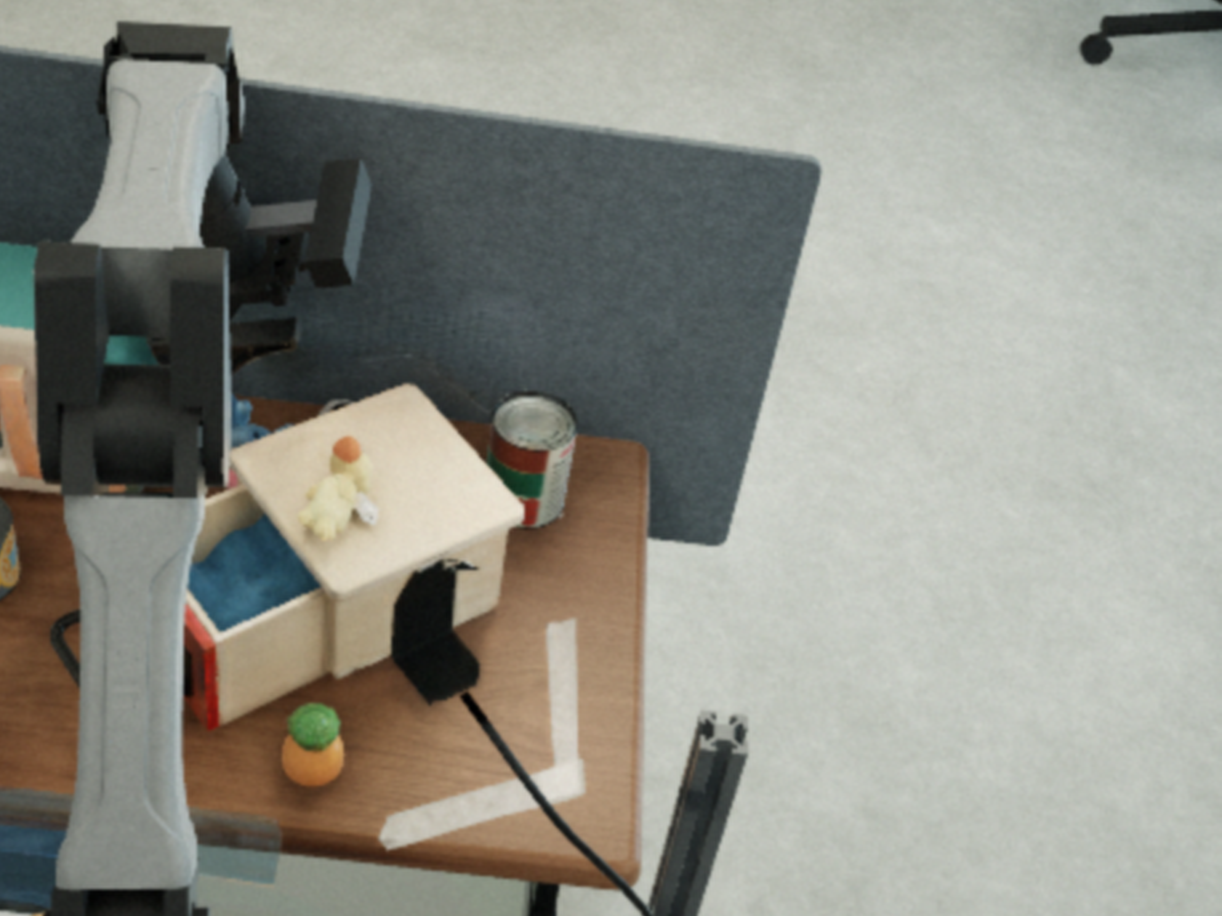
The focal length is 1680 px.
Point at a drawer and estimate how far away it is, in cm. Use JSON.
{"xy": [296, 653], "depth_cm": 108.4}
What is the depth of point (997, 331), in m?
2.549
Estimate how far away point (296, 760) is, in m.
1.045
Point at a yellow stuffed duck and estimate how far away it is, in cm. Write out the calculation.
Location: (331, 501)
Endpoints: (322, 479), (377, 510)
Size in the image = sqrt((377 - 322)^2 + (510 - 479)^2) = 63 px
Real size ≈ 4.2 cm
Depth = focal length * real size / size in the image = 1680 * 4.2 / 63 = 112.0 cm
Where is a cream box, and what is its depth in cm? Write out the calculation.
Location: (371, 581)
Endpoints: (338, 410), (475, 686)
Size in the image = sqrt((475 - 338)^2 + (686 - 410)^2) = 308 px
Real size ≈ 21.1 cm
Depth = focal length * real size / size in the image = 1680 * 21.1 / 308 = 115.1 cm
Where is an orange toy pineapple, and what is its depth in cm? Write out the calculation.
Location: (310, 754)
Endpoints: (312, 702), (312, 785)
Size in the image = 785 - 702 = 83 px
Real size ≈ 5.1 cm
Depth = focal length * real size / size in the image = 1680 * 5.1 / 83 = 103.2 cm
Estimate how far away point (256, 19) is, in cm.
299.4
